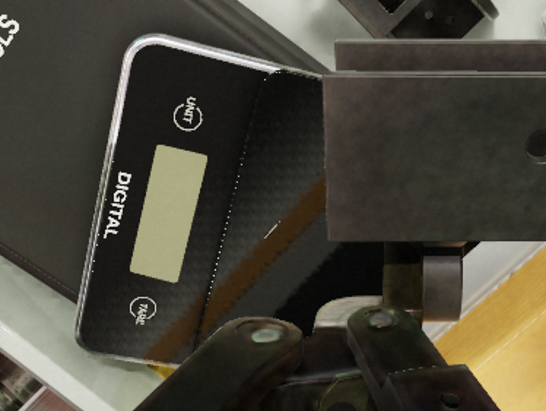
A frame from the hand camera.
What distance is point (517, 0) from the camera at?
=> 33.0 centimeters
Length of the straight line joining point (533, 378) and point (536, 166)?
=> 11.5 centimeters
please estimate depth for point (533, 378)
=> 22.3 centimeters
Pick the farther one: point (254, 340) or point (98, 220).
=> point (98, 220)
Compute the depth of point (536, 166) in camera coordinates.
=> 13.0 centimeters
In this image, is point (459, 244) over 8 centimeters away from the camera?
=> yes
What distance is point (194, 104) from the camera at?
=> 32.2 centimeters
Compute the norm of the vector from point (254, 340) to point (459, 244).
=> 4.7 centimeters
